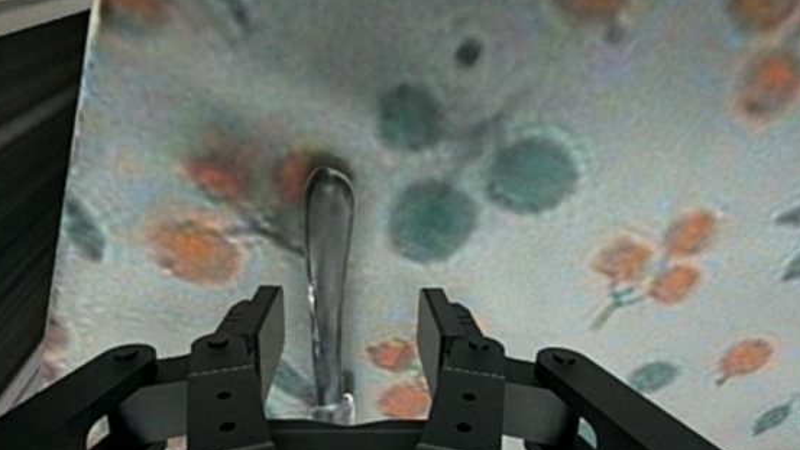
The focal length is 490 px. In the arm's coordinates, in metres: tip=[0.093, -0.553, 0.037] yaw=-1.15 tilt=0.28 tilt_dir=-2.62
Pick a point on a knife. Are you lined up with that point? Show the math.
Knife: at (324, 326)
Where the gripper would land: (349, 259)
Gap right in the picture ≈ -0.009 m
Gap up in the picture ≈ -0.021 m
Picture right, in the arm's axes = (cos(yaw), sin(yaw)) = (cos(-1.15), sin(-1.15)) = (0.408, -0.913)
Picture up, in the arm's axes = (-sin(yaw), cos(yaw)) = (0.913, 0.408)
Move = gap right × picture right + gap up × picture up = -0.009 × (0.408, -0.913) + (-0.021) × (0.913, 0.408) = (-0.023, 0.000) m
Goal = tip + move = (0.093, -0.553) + (-0.023, 0.000) = (0.070, -0.553) m
Distance to move = √((-0.023)² + 0.000²) = 0.023 m
Lined up (within 0.02 m)? 0.023 ≥ 0.02, so no
